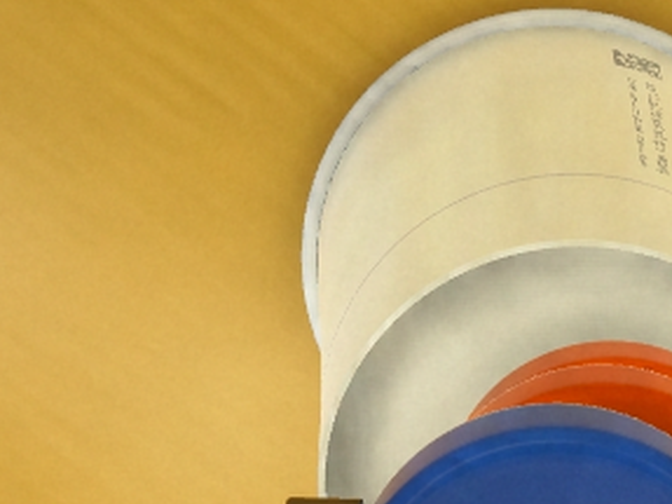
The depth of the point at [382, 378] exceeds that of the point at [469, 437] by 5.4 centimetres.
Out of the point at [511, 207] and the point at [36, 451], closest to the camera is the point at [511, 207].
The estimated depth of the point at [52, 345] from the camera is 31.3 centimetres.
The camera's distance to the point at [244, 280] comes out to 30.6 centimetres.
